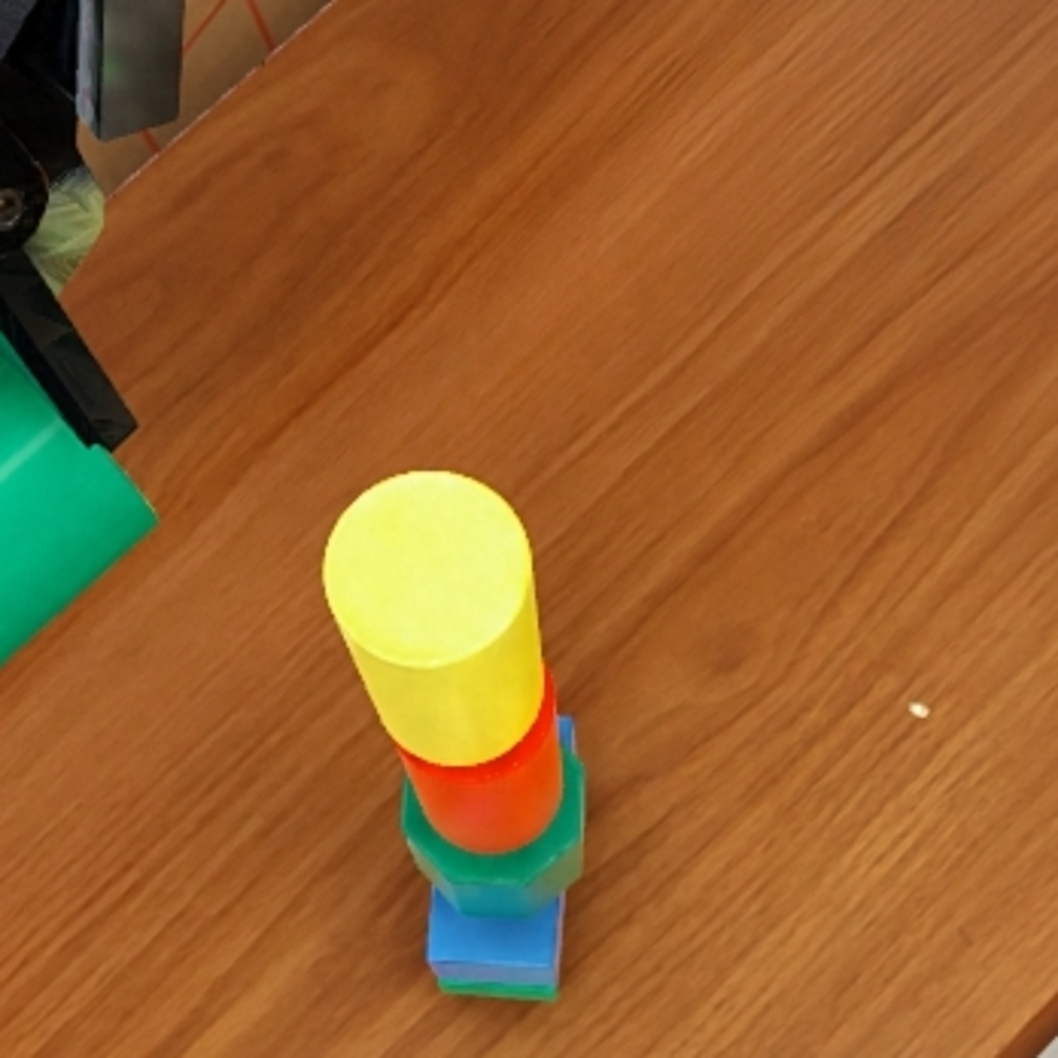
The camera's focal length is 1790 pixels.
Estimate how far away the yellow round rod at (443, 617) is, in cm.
27.4
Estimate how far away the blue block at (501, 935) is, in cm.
40.4
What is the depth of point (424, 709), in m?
0.276
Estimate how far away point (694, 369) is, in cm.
48.6
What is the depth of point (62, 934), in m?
0.456
